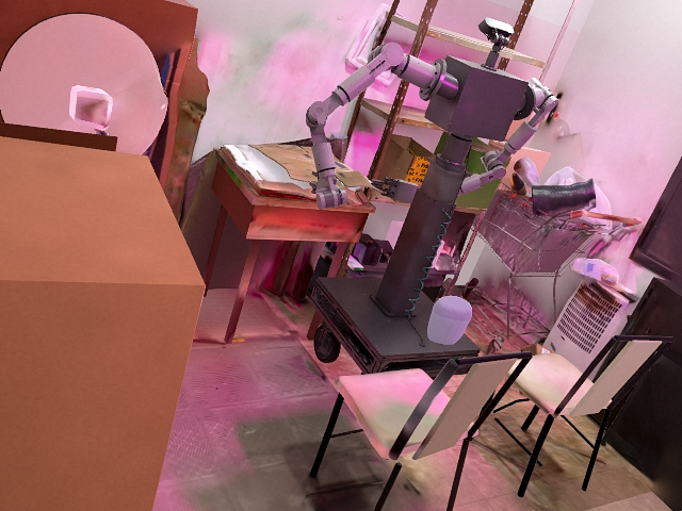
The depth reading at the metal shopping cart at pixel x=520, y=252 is 366 cm.
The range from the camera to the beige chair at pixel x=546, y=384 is 281 cm.
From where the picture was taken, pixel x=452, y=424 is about 210 cm away.
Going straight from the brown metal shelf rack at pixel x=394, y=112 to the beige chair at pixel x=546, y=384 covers 142 cm.
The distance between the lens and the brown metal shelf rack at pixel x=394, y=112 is 309 cm.
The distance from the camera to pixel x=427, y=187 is 277 cm.
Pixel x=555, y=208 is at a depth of 353 cm.
